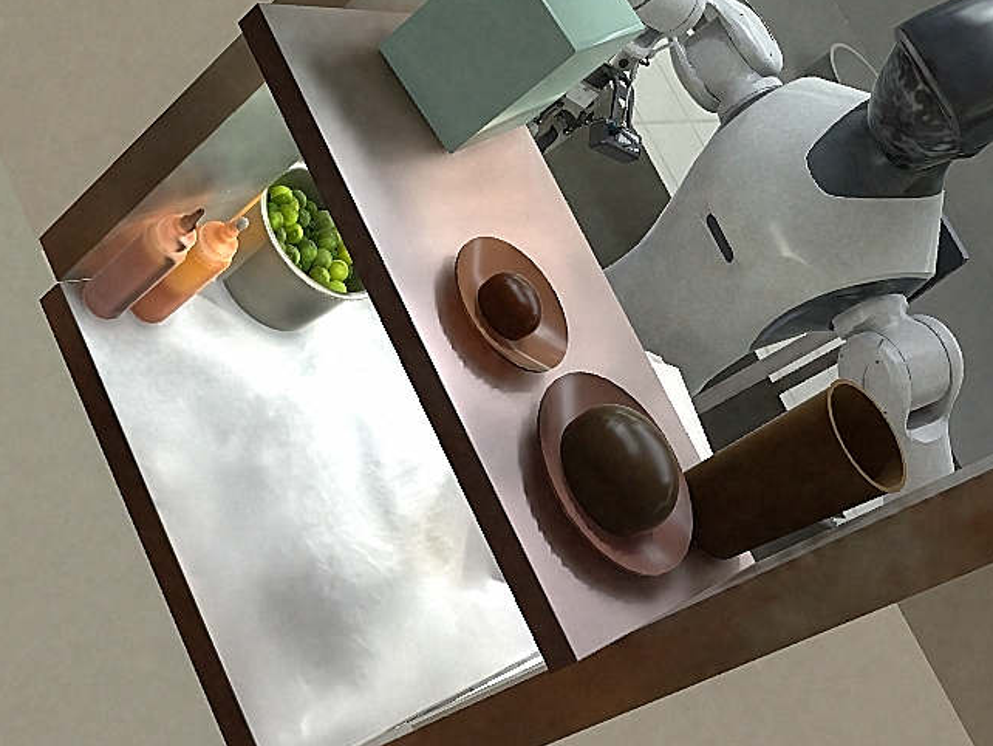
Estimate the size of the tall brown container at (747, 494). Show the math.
Real span ~ 16.9 cm
Opposite edges: (691, 505), (892, 425)
Span in the image = sqrt((892 - 691)**2 + (505 - 425)**2) = 216 px
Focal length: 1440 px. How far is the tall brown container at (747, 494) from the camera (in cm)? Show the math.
Depth = focal length * real span / span in the image = 1440 * 16.9 / 216 = 112.7 cm
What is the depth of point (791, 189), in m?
1.801
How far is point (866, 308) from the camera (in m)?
1.813
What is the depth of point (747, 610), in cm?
99.7
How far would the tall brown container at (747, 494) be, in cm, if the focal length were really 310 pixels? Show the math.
Depth = focal length * real span / span in the image = 310 * 16.9 / 216 = 24.3 cm
